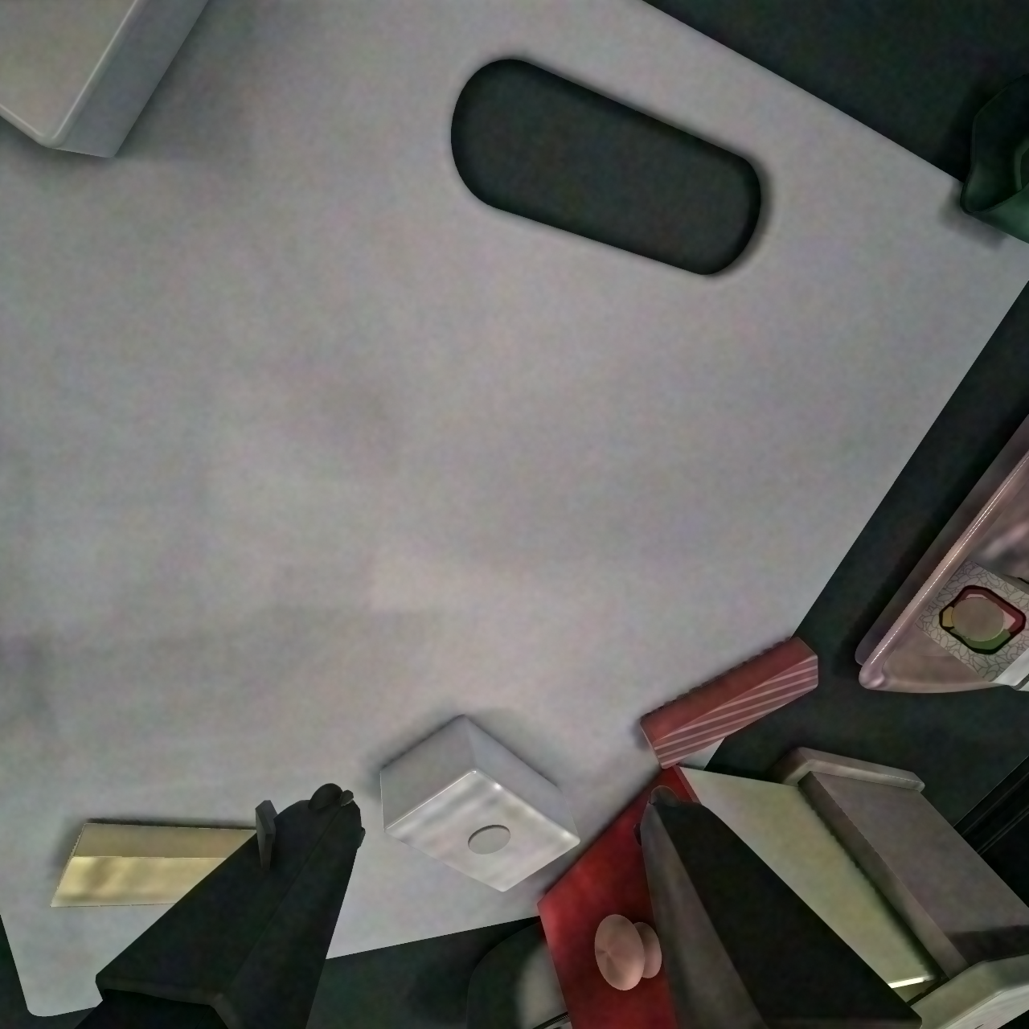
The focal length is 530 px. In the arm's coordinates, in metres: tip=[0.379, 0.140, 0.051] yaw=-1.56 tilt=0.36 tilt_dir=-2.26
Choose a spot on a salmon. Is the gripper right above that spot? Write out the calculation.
Salmon: at (779, 677)
Where the gripper would land: (426, 540)
Error right in the picture: about 0.132 m
Error up in the picture: about -0.084 m
Picture right, in the arm's axes = (cos(yaw), sin(yaw)) = (cos(-1.56), sin(-1.56)) = (0.011, -1.000)
Picture up, in the arm's axes = (-sin(yaw), cos(yaw)) = (1.000, 0.011)
Move = error right * picture right + error up * picture up = 0.132 * (0.011, -1.000) + (-0.084) * (1.000, 0.011) = (-0.083, -0.133) m
Target = tip + move = (0.379, 0.140) + (-0.083, -0.133) = (0.296, 0.007) m
Distance to move = sqrt((-0.083)^2 + (-0.133)^2) = 0.157 m
Lined up (within 0.02 m)? 0.157 >= 0.02, so no
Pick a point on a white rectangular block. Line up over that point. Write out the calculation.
White rectangular block: at (502, 825)
Where the gripper would land: (426, 540)
Error right in the picture: about 0.013 m
Error up in the picture: about -0.109 m
Picture right, in the arm's axes = (cos(yaw), sin(yaw)) = (cos(-1.56), sin(-1.56)) = (0.011, -1.000)
Picture up, in the arm's axes = (-sin(yaw), cos(yaw)) = (1.000, 0.011)
Move = error right * picture right + error up * picture up = 0.013 * (0.011, -1.000) + (-0.109) * (1.000, 0.011) = (-0.109, -0.014) m
Target = tip + move = (0.379, 0.140) + (-0.109, -0.014) = (0.270, 0.126) m
Distance to move = sqrt((-0.109)^2 + (-0.014)^2) = 0.110 m
Lined up to begin with (within 0.02 m)? 0.110 >= 0.02, so no
